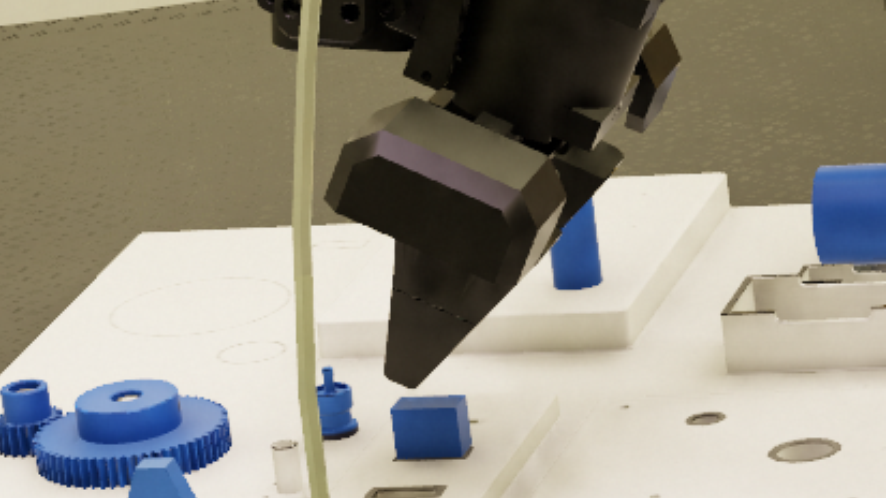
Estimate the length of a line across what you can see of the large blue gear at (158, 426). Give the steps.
True size ≈ 6.3 cm
Edge pixels: (34, 453), (227, 411)
Size in pixels = √((227 − 34)² + (453 − 411)²) = 198 px
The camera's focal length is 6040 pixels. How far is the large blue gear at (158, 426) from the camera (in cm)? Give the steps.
Distance = focal length × true size ÷ size in pixels = 6040 × 6.3 ÷ 198 = 192.2 cm
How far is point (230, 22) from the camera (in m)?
2.459
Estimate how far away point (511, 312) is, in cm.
196.8
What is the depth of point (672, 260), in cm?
201.1
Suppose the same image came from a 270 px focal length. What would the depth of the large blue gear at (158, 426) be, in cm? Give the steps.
Distance = focal length × true size ÷ size in pixels = 270 × 6.3 ÷ 198 = 8.6 cm
